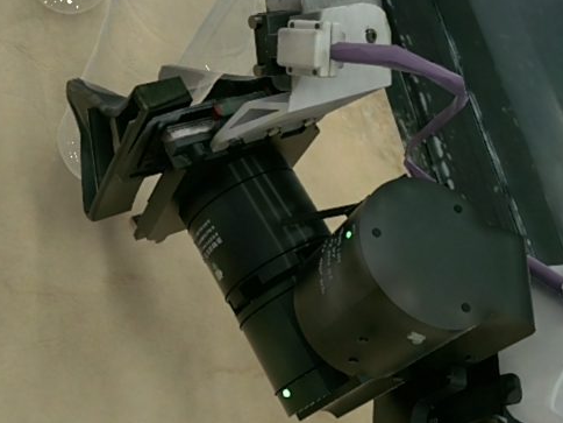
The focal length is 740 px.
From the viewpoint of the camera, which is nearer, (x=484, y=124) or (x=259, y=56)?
(x=259, y=56)

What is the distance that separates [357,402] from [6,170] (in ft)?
0.834

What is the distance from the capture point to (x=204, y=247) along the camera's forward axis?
32.8 cm

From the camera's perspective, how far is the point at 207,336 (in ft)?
1.500

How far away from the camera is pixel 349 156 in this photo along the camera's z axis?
1.925ft

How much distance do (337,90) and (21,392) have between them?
0.237 m

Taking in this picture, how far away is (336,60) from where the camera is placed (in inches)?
9.87

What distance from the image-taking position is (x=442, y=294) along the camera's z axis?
0.808 feet

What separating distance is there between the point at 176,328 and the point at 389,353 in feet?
0.704

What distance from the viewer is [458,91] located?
266mm

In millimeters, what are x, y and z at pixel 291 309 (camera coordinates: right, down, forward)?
(4, 40, 305)

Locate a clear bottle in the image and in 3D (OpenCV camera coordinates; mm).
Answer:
(190, 8), at (-38, -85, 306)

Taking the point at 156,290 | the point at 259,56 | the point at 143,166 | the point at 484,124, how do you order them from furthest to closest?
the point at 484,124
the point at 156,290
the point at 143,166
the point at 259,56

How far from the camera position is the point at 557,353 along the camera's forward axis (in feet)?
0.944

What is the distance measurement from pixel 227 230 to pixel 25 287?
158 mm

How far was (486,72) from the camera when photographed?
2.380 ft

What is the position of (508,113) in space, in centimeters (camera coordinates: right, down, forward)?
(21.6, -9.3, 71.3)

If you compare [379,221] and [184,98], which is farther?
[184,98]
